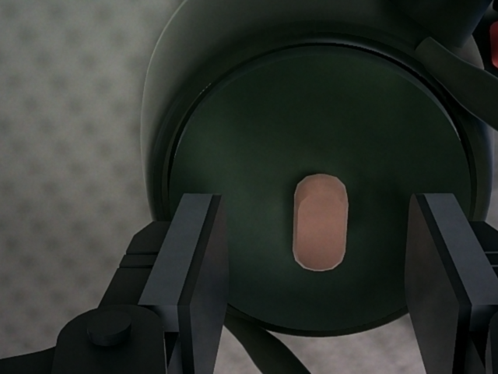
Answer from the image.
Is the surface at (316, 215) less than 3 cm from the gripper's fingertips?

Yes

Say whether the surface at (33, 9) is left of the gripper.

Yes

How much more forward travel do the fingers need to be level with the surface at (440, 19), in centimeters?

4.7 cm

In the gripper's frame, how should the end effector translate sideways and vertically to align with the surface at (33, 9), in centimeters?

7.9 cm to the left, 2.5 cm up

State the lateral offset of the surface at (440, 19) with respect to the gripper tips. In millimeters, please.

27 mm to the right

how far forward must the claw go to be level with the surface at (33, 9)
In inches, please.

3.8 in

